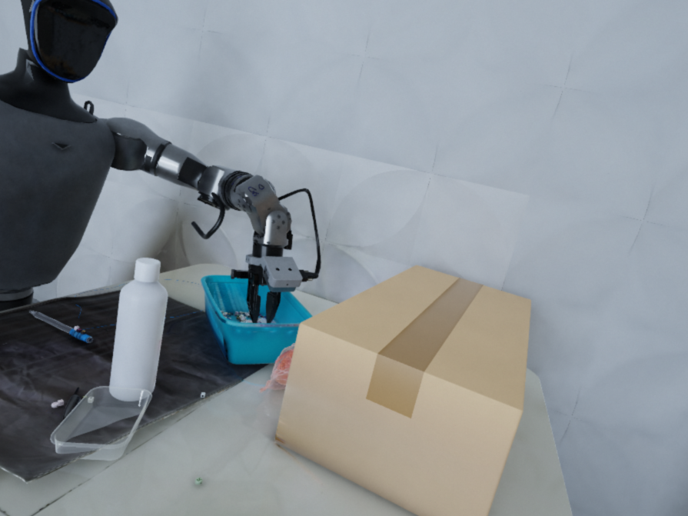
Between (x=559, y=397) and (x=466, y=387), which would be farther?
(x=559, y=397)

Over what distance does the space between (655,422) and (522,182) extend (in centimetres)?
52.7

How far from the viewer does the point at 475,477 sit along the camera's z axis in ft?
1.311

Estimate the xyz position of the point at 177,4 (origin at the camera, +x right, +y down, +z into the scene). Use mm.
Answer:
(-395, -603, 1032)

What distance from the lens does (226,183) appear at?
712mm

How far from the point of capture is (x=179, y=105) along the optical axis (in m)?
1.068

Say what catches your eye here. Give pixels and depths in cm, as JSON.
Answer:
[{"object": "small clear tub", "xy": [92, 411], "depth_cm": 47.2}, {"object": "clear pen", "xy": [83, 335], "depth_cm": 60.4}, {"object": "tall white bottle", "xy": [141, 365], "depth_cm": 49.1}, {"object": "cardboard box", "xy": [367, 371], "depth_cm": 43.2}]

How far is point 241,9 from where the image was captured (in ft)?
3.240

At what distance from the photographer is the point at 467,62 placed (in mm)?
851

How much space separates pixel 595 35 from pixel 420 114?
33.8 cm

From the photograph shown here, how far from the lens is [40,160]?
24.21 inches

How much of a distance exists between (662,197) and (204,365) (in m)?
0.830

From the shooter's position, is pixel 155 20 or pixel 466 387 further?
pixel 155 20

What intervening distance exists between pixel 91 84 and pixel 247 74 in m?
0.457

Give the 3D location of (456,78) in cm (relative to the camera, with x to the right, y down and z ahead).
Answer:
(22.8, -36.2, 86.5)

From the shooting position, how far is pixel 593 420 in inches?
33.83

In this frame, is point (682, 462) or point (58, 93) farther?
point (682, 462)

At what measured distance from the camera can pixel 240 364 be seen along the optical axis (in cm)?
63.8
